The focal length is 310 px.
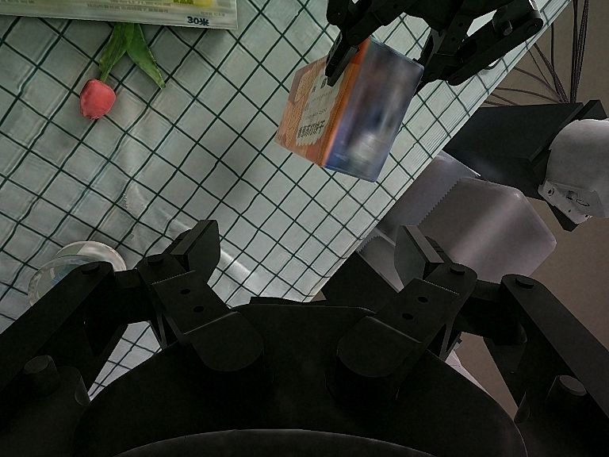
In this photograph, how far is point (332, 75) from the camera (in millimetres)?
234

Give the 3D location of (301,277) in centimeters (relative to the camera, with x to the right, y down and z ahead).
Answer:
(-0.5, 8.7, 55.2)

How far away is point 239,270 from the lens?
1.697 ft

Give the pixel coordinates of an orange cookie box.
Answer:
[322,129]

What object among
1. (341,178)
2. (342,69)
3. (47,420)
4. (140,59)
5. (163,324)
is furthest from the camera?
(341,178)

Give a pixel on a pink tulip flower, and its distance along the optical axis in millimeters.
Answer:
[101, 98], 372 millimeters

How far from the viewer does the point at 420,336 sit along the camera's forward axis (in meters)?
0.067

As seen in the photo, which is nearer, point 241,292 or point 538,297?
point 538,297

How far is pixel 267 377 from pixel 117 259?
0.468 meters

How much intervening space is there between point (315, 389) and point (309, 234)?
1.534 ft

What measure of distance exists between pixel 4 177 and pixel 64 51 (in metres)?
0.178

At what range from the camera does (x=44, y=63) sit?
37.1cm

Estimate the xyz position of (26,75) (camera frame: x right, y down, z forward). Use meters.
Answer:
(-0.333, -0.183, 0.369)

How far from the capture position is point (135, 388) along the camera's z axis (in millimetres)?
61

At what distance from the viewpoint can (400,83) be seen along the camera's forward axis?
22.4 centimetres

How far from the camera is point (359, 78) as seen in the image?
8.58 inches

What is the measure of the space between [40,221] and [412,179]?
57.1 centimetres

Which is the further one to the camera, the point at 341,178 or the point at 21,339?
the point at 341,178

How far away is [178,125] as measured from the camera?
1.397 feet
